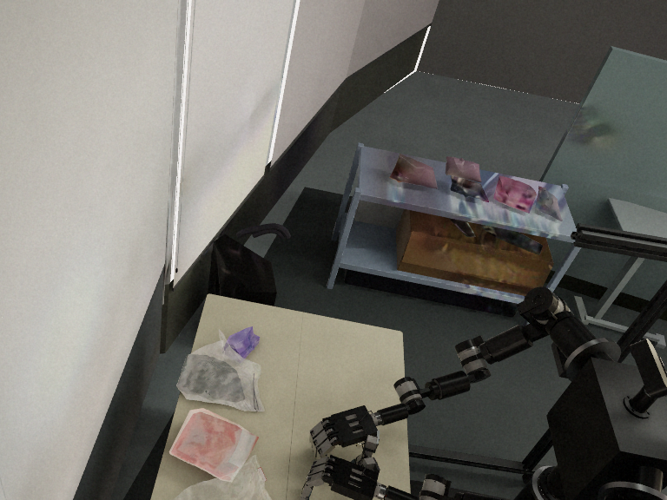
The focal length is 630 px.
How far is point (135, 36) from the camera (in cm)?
163.6
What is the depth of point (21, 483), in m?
1.447
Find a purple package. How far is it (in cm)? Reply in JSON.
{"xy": [247, 343], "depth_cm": 233.7}
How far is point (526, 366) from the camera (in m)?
3.560
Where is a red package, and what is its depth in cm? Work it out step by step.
Location: (201, 437)
Opposite edges: (181, 427), (245, 459)
Span in pixels = √((245 - 181)² + (459 - 427)²) = 72 px
True span ≈ 22.6 cm
Depth = focal length · true span / span in pixels = 630 · 22.6 / 72 = 197.8 cm
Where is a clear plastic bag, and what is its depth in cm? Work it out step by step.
Location: (237, 373)
Opposite edges: (185, 360), (259, 375)
Span in pixels = √((259 - 185)² + (375 - 360)²) = 76 px
True span ≈ 27.1 cm
Depth = focal length · true span / span in pixels = 630 · 27.1 / 76 = 224.6 cm
